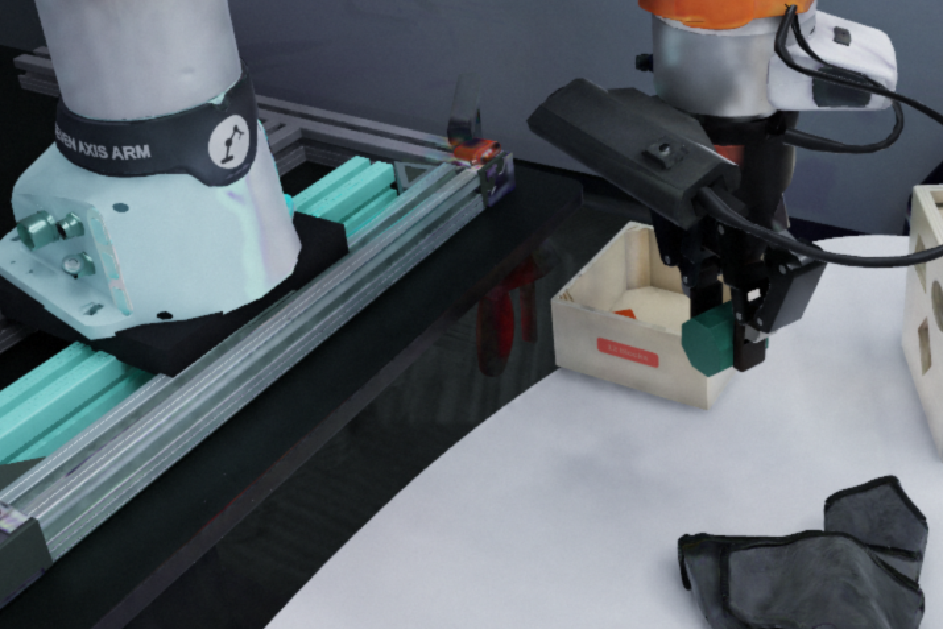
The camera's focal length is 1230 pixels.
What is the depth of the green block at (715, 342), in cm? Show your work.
Physical size ≈ 3.7 cm
Endpoints: (701, 312), (727, 367)
Size in pixels = √((727 - 701)² + (367 - 312)²) = 61 px
Depth = focal length · physical size / size in pixels = 1230 · 3.7 / 61 = 74.6 cm
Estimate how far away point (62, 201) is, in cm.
78.7
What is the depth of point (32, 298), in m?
0.82
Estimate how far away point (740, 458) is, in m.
0.86
